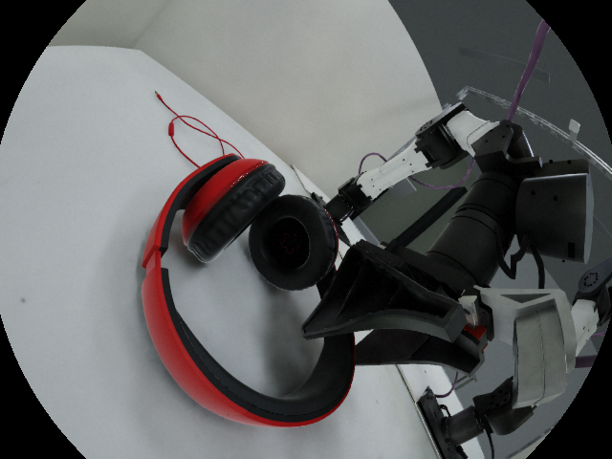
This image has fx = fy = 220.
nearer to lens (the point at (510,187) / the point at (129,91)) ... point at (510,187)
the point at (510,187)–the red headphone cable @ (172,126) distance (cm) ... 38.6
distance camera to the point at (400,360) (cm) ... 14.7
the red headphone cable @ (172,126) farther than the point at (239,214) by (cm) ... 12.6
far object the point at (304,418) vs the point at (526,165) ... point at (526,165)
